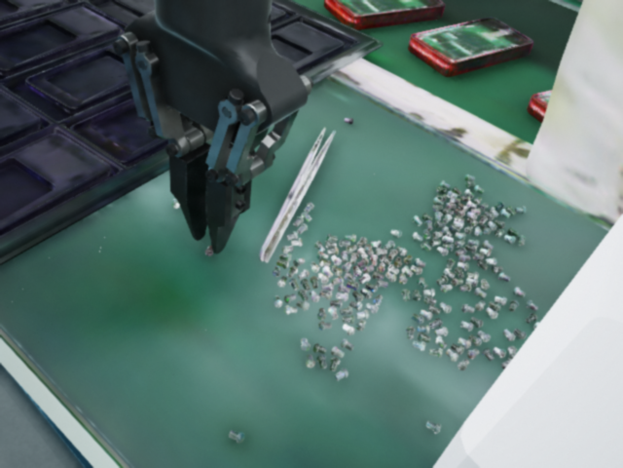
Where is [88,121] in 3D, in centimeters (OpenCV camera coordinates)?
(-15.4, -7.7, 45.2)

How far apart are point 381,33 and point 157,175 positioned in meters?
0.332

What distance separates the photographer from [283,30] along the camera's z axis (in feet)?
1.906

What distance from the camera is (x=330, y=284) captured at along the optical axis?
36.8 cm

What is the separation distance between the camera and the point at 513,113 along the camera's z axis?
57.4 centimetres

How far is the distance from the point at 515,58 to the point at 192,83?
445mm

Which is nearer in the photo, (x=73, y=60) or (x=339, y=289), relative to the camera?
(x=339, y=289)

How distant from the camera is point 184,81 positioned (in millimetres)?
298

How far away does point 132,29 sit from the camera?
0.303 metres

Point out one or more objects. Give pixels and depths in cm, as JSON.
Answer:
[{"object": "silver tweezers", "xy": [284, 221], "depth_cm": 39.6}, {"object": "black tray", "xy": [100, 192], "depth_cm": 39.8}]

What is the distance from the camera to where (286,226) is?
0.402 m

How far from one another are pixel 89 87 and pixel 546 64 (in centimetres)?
43.5

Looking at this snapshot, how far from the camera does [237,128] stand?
291mm

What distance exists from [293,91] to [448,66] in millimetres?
355

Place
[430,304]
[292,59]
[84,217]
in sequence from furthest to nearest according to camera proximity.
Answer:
1. [292,59]
2. [84,217]
3. [430,304]

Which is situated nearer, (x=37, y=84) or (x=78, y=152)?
(x=78, y=152)

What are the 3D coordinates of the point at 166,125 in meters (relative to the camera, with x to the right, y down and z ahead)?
(-0.070, -0.052, 0.317)

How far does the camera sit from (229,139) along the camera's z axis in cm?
29.5
